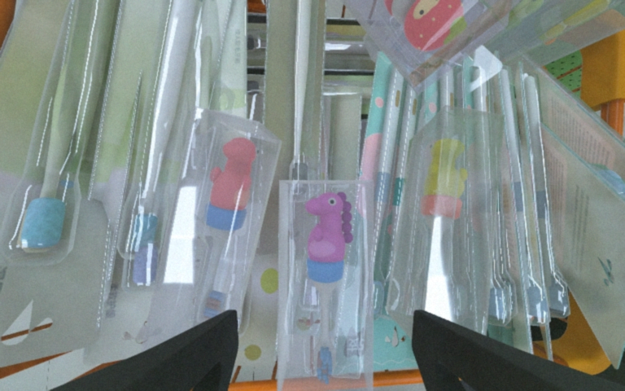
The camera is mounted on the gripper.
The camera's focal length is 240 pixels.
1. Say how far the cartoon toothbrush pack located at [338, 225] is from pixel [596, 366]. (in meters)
roughly 0.264 meters
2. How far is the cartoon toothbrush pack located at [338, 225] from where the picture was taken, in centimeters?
roughly 12.5 centimeters
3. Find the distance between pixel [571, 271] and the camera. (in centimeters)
roughly 17.8 centimeters
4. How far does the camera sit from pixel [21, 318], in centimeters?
roughly 93.6 centimeters
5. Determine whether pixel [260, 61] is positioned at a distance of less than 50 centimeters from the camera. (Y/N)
Y
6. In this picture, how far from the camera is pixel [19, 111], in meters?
roughly 0.124 meters
